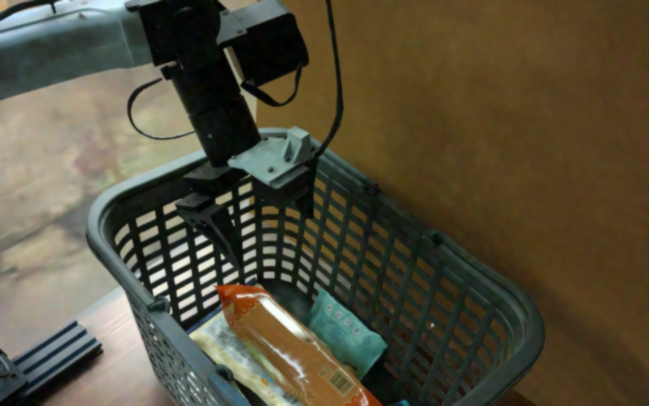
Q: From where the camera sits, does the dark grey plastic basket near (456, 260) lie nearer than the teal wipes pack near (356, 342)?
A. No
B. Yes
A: B
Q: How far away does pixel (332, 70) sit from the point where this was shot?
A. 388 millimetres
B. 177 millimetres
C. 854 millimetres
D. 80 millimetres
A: C
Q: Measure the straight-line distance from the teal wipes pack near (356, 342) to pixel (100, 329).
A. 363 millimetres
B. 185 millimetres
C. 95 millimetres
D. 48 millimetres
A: A
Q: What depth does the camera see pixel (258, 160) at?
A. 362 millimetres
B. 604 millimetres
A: B
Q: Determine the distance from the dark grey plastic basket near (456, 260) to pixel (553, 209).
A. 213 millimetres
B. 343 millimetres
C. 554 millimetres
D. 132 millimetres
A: D
